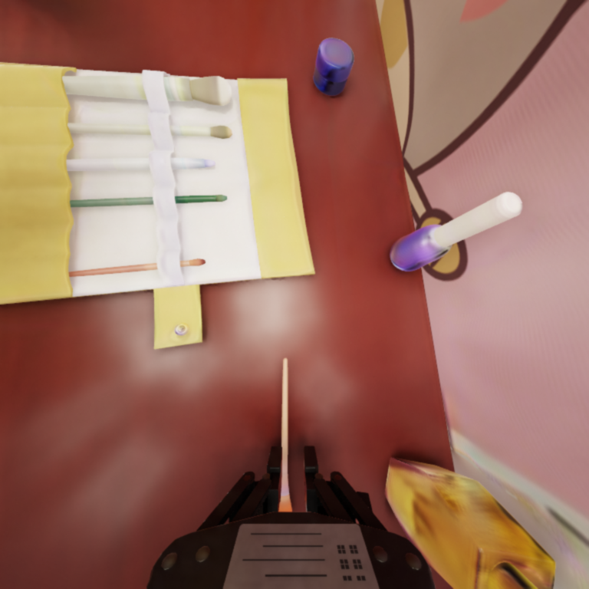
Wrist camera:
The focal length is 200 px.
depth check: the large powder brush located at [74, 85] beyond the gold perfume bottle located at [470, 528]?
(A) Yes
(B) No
A

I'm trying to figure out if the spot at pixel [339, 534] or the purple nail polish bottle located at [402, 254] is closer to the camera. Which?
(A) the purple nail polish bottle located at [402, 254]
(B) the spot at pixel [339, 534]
B

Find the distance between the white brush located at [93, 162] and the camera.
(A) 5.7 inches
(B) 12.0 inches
A

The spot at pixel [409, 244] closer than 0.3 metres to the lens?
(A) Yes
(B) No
A

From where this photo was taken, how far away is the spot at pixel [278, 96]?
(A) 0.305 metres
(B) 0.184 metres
B

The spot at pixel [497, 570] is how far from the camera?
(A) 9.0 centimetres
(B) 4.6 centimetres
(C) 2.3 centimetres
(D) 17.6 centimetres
A

